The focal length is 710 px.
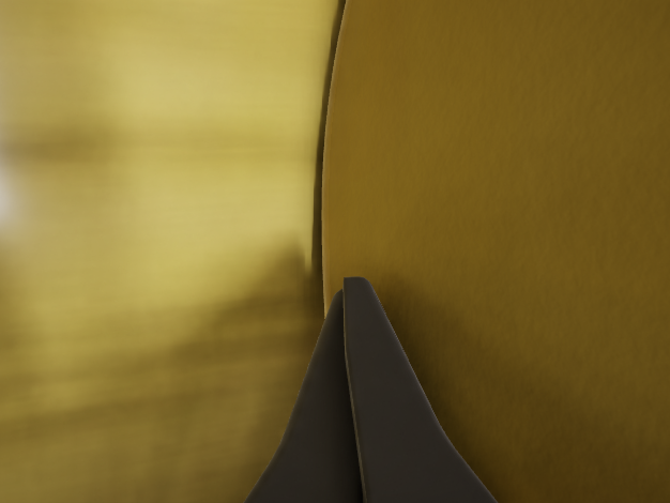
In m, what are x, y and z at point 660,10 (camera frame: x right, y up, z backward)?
(0.029, 0.022, -0.064)

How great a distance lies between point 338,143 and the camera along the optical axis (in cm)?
10.8

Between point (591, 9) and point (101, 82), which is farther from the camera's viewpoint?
point (101, 82)

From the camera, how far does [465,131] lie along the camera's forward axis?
0.278 ft

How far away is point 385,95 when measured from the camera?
0.098m

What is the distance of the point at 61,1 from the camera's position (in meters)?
0.096

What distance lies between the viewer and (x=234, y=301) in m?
0.114

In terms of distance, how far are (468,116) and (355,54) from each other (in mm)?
28

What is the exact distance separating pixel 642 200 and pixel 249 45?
0.212ft

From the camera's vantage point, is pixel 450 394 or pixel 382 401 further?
pixel 450 394

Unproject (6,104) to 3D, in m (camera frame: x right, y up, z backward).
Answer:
(-0.044, 0.020, -0.095)

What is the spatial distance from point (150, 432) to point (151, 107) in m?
0.050

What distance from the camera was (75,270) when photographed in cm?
10.3

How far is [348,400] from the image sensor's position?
71 millimetres

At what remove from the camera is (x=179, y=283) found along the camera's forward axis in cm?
11.0

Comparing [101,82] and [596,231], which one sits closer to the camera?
[596,231]

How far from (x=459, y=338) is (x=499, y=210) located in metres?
0.017

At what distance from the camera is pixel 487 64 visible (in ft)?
0.269

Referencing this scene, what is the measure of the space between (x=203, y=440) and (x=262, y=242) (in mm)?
34

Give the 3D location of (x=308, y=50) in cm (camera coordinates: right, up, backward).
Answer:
(-0.4, 3.1, -11.2)
